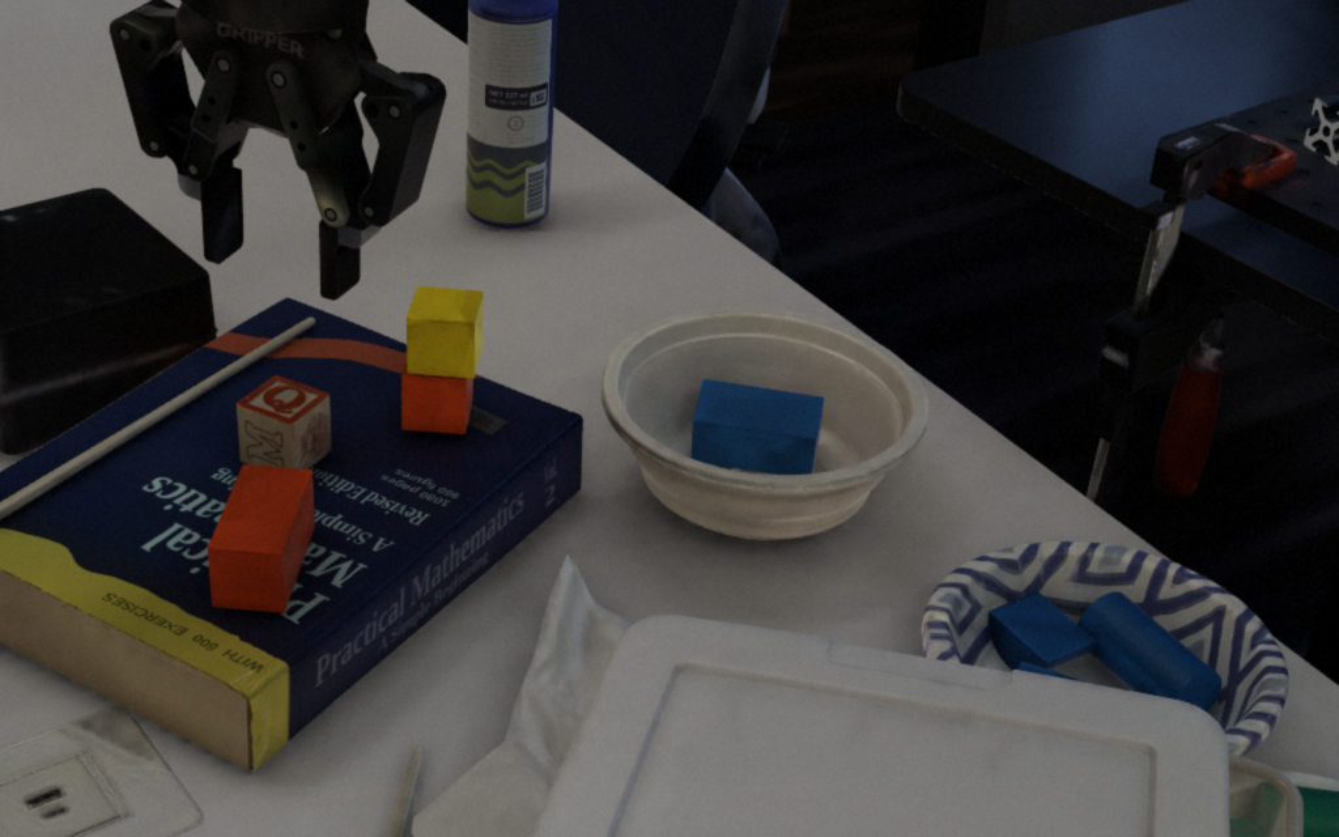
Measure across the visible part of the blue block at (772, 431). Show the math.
Actual size ≈ 6.2 cm
Edges: (693, 419), (819, 439)
Apparent size = √((819 − 693)² + (439 − 419)²) = 128 px
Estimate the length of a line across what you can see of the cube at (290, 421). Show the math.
Actual size ≈ 4.0 cm
Edges: (238, 424), (330, 420)
Apparent size = √((330 − 238)² + (424 − 420)²) = 92 px
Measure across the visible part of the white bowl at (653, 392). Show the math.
Actual size ≈ 14.7 cm
Edges: (610, 423), (927, 423)
Apparent size = 927 − 610 = 317 px
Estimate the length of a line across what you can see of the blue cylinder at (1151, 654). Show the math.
Actual size ≈ 2.9 cm
Edges: (1125, 685), (1170, 633)
Apparent size = √((1170 − 1125)² + (685 − 633)²) = 69 px
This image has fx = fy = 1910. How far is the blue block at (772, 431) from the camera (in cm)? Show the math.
Distance from the camera = focal length × actual size ÷ apparent size = 1910 × 6.2 ÷ 128 = 92.5 cm
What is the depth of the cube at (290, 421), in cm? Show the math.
Distance from the camera = focal length × actual size ÷ apparent size = 1910 × 4.0 ÷ 92 = 83.0 cm
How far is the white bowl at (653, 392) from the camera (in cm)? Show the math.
Distance from the camera = focal length × actual size ÷ apparent size = 1910 × 14.7 ÷ 317 = 88.6 cm
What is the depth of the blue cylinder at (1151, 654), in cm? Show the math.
Distance from the camera = focal length × actual size ÷ apparent size = 1910 × 2.9 ÷ 69 = 80.3 cm
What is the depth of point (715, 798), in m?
0.58
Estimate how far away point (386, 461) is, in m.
0.86
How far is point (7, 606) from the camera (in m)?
0.78
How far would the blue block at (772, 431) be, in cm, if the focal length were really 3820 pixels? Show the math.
Distance from the camera = focal length × actual size ÷ apparent size = 3820 × 6.2 ÷ 128 = 185.0 cm
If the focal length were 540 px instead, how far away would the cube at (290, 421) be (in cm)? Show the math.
Distance from the camera = focal length × actual size ÷ apparent size = 540 × 4.0 ÷ 92 = 23.5 cm
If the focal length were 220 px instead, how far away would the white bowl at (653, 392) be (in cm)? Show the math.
Distance from the camera = focal length × actual size ÷ apparent size = 220 × 14.7 ÷ 317 = 10.2 cm
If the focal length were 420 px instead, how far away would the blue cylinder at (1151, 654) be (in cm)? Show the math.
Distance from the camera = focal length × actual size ÷ apparent size = 420 × 2.9 ÷ 69 = 17.7 cm
